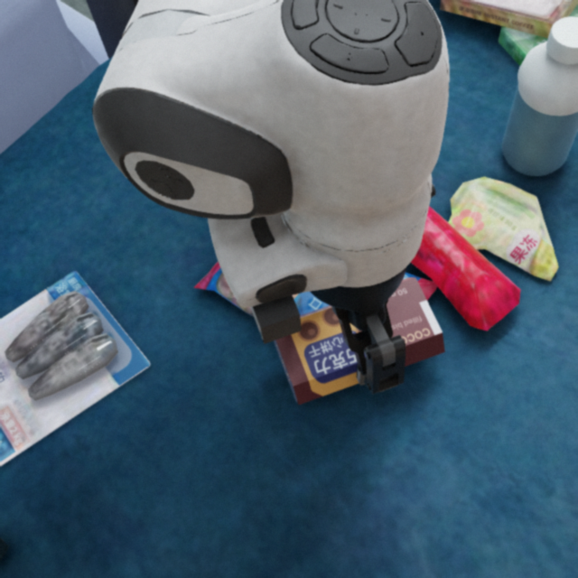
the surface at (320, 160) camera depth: 13.9 inches.
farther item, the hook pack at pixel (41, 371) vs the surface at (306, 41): The hook pack at pixel (41, 371).
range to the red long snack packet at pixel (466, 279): 25.8 inches.
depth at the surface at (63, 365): 26.2 inches.
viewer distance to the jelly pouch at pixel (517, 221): 27.7 inches.
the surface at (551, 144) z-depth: 27.3 inches.
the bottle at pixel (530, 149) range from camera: 27.8 inches.
